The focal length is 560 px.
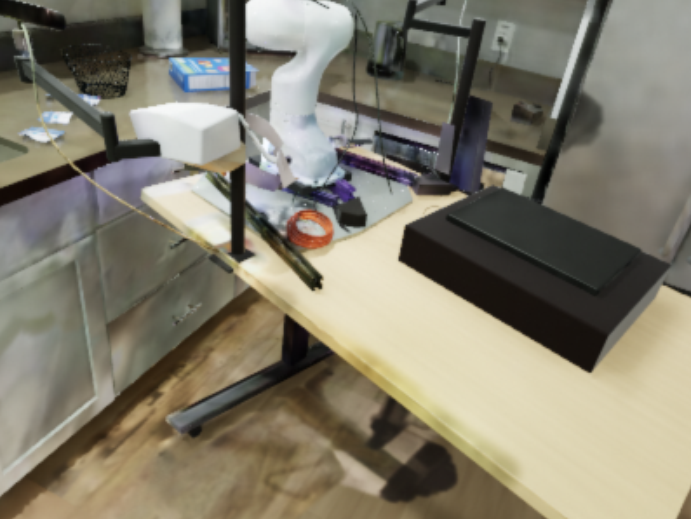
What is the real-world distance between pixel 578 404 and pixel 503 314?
0.215m

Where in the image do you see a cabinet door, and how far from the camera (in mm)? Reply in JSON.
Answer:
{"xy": [7, 408], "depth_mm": 1392}

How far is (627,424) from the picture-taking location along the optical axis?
88.0cm

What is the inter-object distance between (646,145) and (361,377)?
1235 millimetres

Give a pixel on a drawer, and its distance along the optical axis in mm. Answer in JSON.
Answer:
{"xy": [159, 312], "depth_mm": 1805}

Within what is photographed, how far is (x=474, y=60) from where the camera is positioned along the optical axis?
53.20 inches

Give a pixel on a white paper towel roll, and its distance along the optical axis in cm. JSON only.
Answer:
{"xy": [166, 39], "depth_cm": 204.5}

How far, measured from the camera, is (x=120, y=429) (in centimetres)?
179.8

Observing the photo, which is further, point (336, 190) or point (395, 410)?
point (395, 410)

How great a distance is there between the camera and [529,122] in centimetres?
196.8

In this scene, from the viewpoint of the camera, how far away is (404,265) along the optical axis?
119.7 cm

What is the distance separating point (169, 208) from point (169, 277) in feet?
1.851

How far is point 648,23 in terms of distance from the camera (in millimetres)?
1408

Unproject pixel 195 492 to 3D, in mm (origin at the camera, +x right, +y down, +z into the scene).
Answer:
(-429, 669, 1645)

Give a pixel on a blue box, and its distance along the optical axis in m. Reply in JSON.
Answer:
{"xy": [218, 77], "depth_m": 1.803}

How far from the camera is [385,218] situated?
4.451 feet

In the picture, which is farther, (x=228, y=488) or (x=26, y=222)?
(x=228, y=488)

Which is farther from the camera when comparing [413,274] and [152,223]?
[152,223]

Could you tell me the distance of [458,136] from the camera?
4.783ft

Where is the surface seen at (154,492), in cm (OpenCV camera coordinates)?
(-54.3, 66.1, 163.1)

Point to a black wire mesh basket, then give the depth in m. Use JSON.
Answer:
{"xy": [82, 87], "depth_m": 1.684}

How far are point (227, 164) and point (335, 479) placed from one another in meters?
1.132
